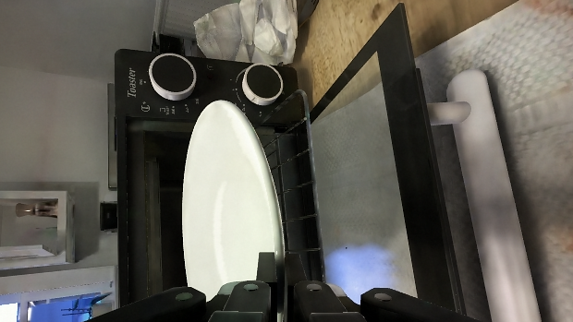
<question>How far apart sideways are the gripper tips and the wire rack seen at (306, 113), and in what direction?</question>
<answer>2.2 centimetres to the right.</answer>
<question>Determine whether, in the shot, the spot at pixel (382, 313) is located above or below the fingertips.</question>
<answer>Below.</answer>
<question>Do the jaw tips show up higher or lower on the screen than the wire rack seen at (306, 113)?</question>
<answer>Lower.</answer>
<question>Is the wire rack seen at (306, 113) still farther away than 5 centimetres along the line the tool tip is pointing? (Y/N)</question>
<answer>Y.</answer>
